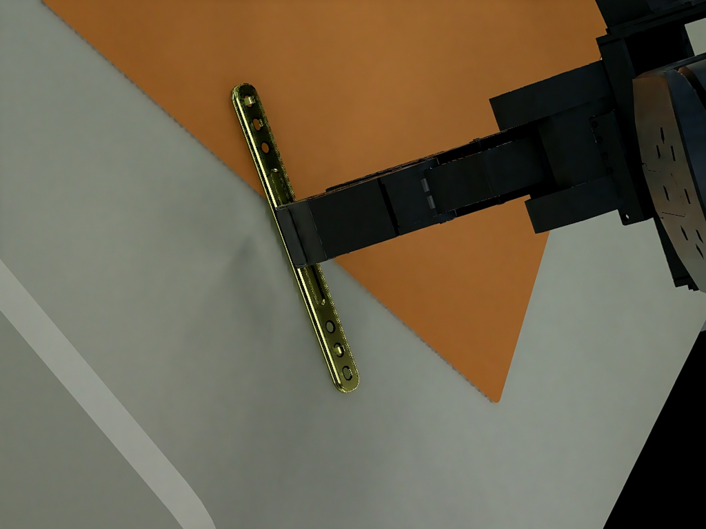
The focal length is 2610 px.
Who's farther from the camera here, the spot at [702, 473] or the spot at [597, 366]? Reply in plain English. Comparing the spot at [702, 473] with the spot at [597, 366], the object at greater depth is the spot at [702, 473].
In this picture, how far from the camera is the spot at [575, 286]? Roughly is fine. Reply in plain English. The photo places the spot at [575, 286] at a depth of 125 centimetres.
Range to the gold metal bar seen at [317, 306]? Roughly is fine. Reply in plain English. The distance from the camera to the gold metal bar seen at [317, 306] is 111 centimetres.
